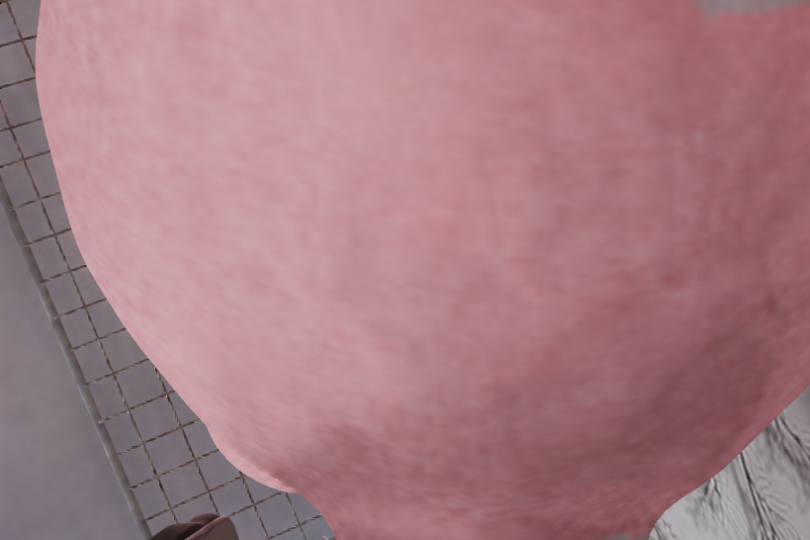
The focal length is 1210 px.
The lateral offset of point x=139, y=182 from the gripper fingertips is 39mm to the left.
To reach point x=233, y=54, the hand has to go left.
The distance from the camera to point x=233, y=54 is 109mm.
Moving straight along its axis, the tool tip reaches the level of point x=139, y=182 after 12mm.
